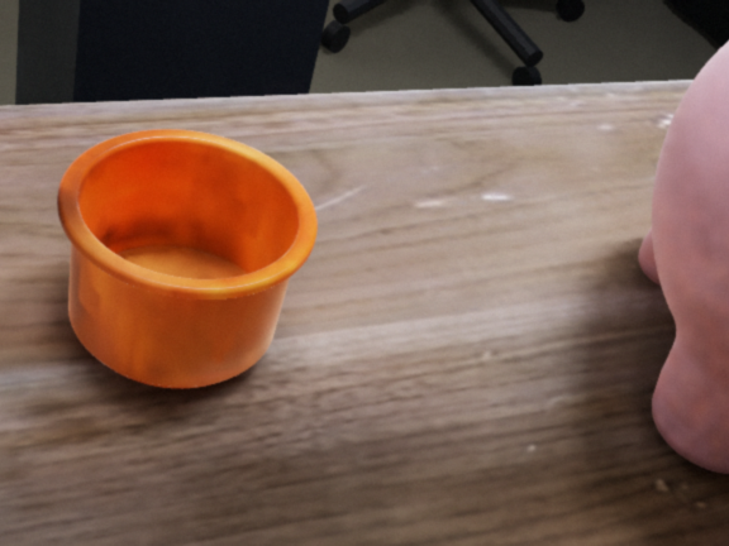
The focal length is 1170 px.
- the spot at pixel <304, 153> vs the orange cup seen at <220, 233>, which is further away
A. the orange cup seen at <220, 233>
B. the spot at pixel <304, 153>
- B. the spot at pixel <304, 153>
- distance camera the spot at pixel <281, 25>
A. 92 cm
B. 65 cm
C. 131 cm
- B. 65 cm
- Tell me how far into the scene the spot at pixel <148, 449> sits, measured from the camera.
A. 11 cm
B. 42 cm
C. 17 cm
D. 26 cm
- D. 26 cm
- does the spot at pixel <77, 215> exceed 10 cm in distance from the camera
A. Yes
B. No
- A. Yes
- How far into the scene is the spot at pixel <166, 266>, counting from the camera?
A. 30 cm
B. 19 cm
C. 48 cm
- A. 30 cm
- Need depth of the spot at pixel <367, 271> from the camera.
A. 48 cm
B. 33 cm
- B. 33 cm
- How far away from the viewer does the spot at pixel <349, 142> sit?
A. 21 cm
B. 37 cm
- B. 37 cm
